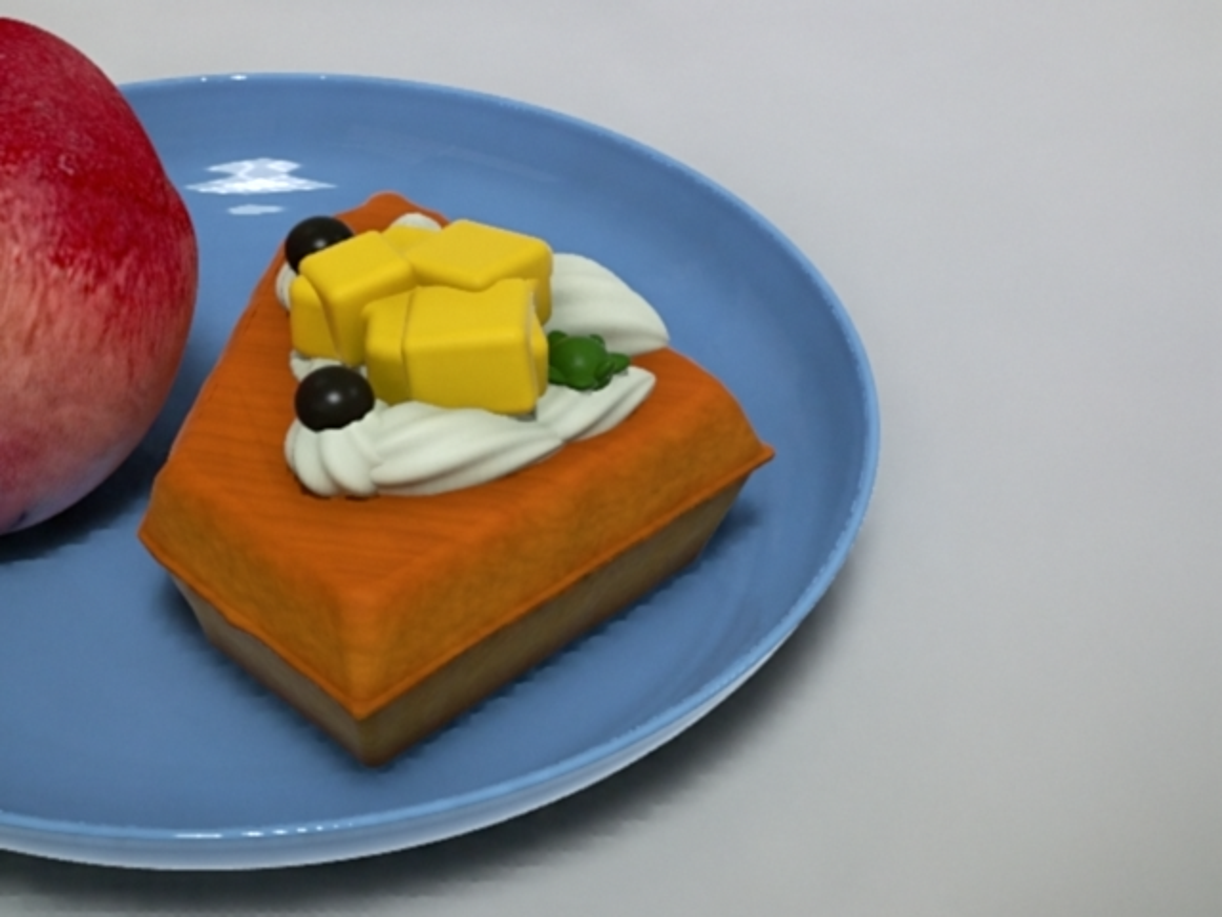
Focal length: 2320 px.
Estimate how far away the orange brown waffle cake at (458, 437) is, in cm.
34.6
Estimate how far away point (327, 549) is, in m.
0.317
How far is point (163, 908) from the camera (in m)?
0.317
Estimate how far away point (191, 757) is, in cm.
33.5
